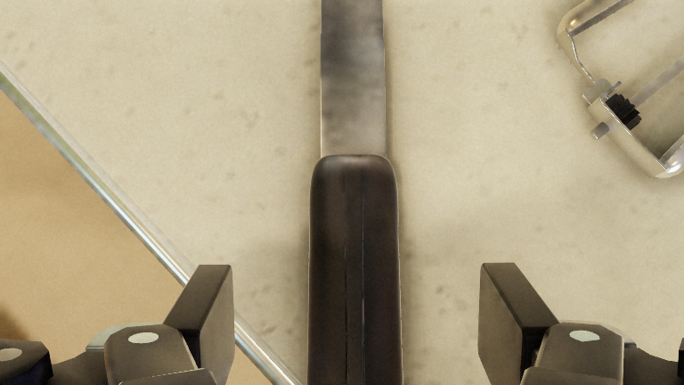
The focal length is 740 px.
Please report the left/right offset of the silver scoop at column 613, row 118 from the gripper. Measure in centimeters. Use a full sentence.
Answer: The lateral offset of the silver scoop at column 613, row 118 from the gripper fingertips is 8.1 centimetres right.
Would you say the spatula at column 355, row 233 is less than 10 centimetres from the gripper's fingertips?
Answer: yep
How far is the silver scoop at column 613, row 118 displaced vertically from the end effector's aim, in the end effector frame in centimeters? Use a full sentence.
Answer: In the end effector frame, the vertical misalignment between the approach axis and the silver scoop at column 613, row 118 is 3.2 centimetres up.
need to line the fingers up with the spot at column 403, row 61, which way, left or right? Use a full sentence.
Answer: To bring the tool in line with the spot at column 403, row 61, nudge it right.
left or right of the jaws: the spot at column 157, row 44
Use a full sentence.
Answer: Relative to the gripper, the spot at column 157, row 44 is on the left.
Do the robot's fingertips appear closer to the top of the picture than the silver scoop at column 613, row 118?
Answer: Nope.
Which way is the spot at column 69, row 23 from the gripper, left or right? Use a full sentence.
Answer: Relative to my fingers, the spot at column 69, row 23 is on my left.
